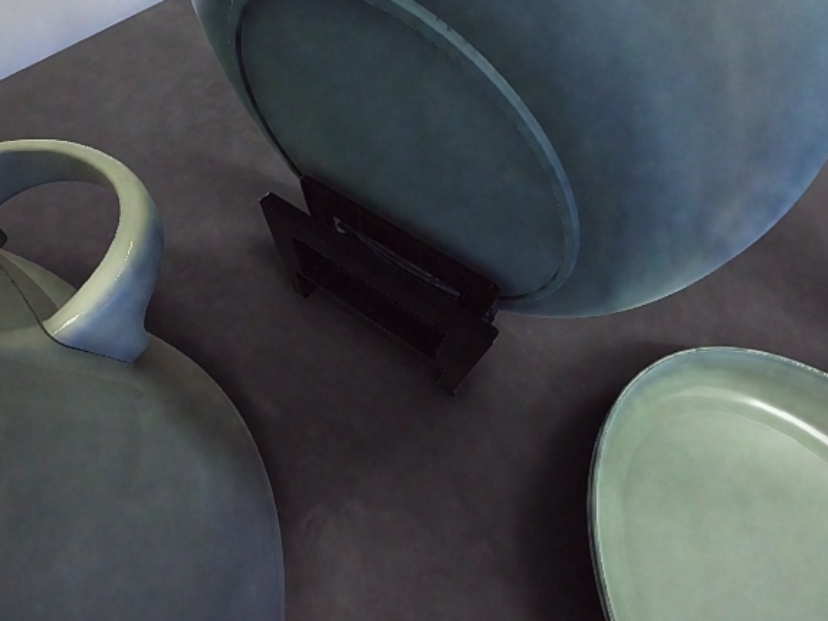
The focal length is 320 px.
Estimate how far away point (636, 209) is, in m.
0.065
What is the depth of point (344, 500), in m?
0.153
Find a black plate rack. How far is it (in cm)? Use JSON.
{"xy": [367, 292], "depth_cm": 17.1}
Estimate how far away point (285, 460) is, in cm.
15.9
